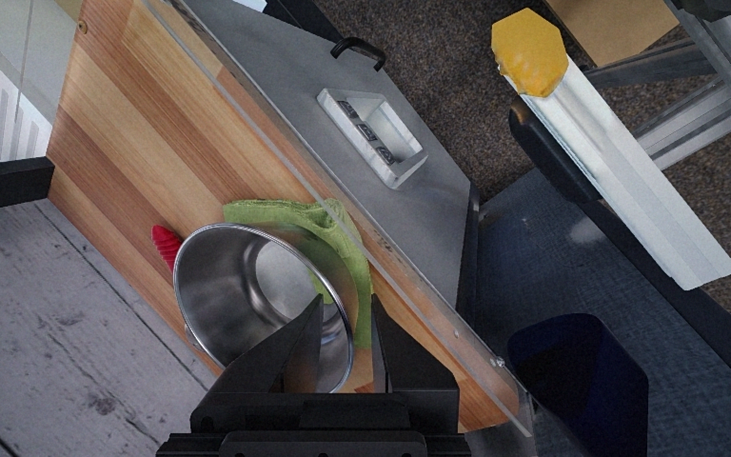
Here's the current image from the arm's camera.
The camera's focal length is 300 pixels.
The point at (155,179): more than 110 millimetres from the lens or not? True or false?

true

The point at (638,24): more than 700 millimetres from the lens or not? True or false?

false

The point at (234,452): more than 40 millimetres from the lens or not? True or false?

true

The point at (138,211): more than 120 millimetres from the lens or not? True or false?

true

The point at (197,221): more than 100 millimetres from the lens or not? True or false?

true

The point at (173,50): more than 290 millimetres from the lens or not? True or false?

false

